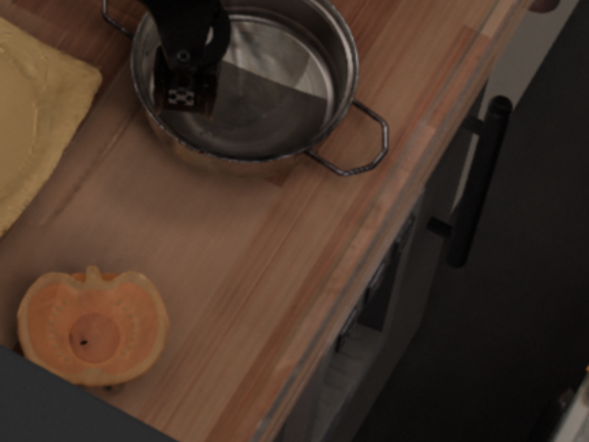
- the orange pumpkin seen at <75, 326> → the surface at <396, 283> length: 0.33m.
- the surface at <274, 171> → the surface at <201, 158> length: 0.03m.
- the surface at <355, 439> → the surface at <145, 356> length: 0.60m.
